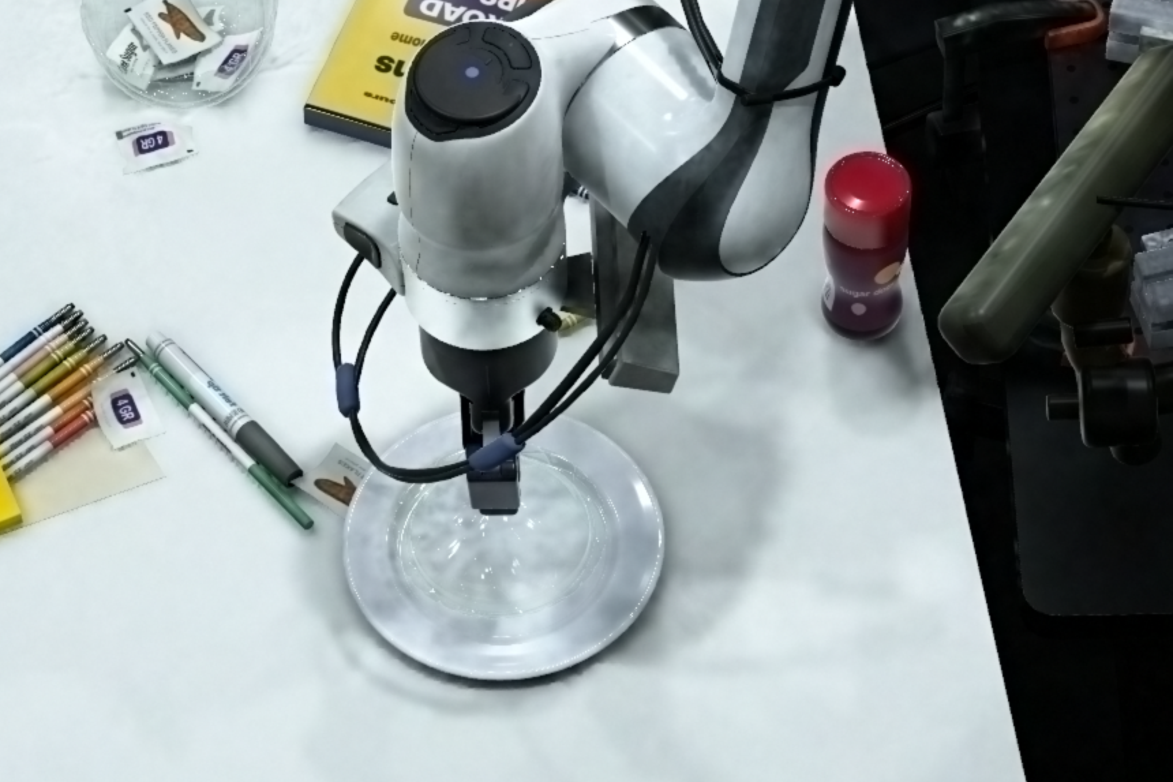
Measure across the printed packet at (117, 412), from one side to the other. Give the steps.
True size: about 3.4 cm
Opposite edges: (98, 421), (149, 399)
Size in pixels = sqrt((149 - 98)^2 + (421 - 399)^2) = 56 px
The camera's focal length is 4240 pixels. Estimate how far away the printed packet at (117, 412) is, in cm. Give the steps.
Distance from the camera = focal length * true size / size in pixels = 4240 * 3.4 / 56 = 257.4 cm
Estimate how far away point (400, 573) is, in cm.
244.6
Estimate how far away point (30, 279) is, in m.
2.587
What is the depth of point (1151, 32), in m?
2.585
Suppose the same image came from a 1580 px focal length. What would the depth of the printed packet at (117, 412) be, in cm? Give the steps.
Distance from the camera = focal length * true size / size in pixels = 1580 * 3.4 / 56 = 95.9 cm
